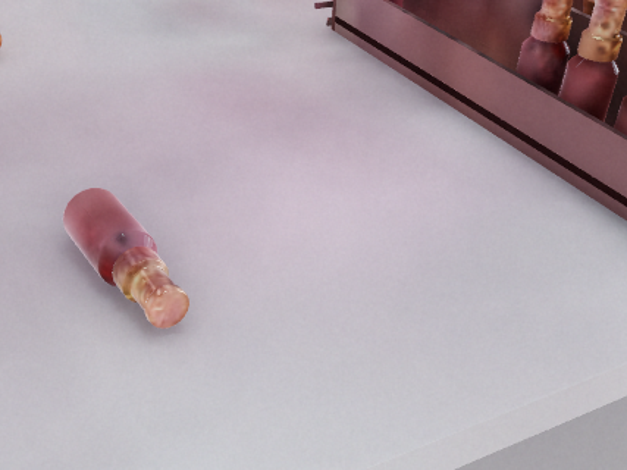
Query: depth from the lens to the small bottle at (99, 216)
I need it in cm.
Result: 25.8 cm
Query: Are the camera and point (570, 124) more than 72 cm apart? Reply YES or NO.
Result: NO
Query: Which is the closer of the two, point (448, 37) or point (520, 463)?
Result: Point (520, 463)
